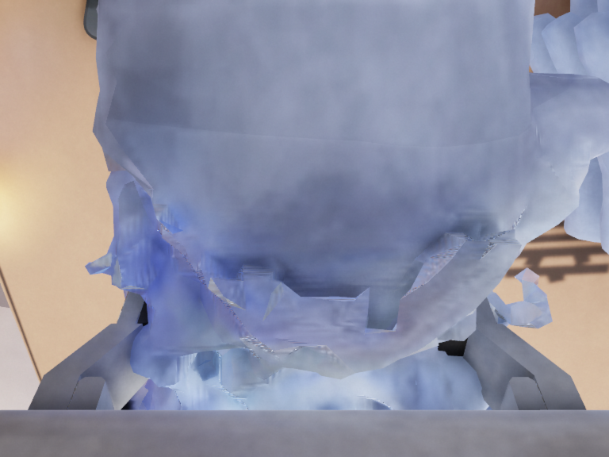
### between the spot at (53,287) and the spot at (435,215) which is further from camera
The spot at (53,287).

### What depth does the camera see the spot at (287,240) at, in centimeters?
~10.5 centimeters.

### Estimate, in the real 3D scene, the distance from the spot at (287,240) to the spot at (435,215). (in centimeters)
~2.7 centimeters.

### Range to the spot at (296,408), in centimeters?
~13.8 centimeters.

### I need to know: is the spot at (166,399) nearer the camera than the spot at (422,423) is? (Y/N)
N.

### Tell me how far it is between the spot at (296,408) and the spot at (166,399). (in centimeters)
~4.2 centimeters.

### Report the depth value at the spot at (247,293). (in centimeters)
~10.1 centimeters.

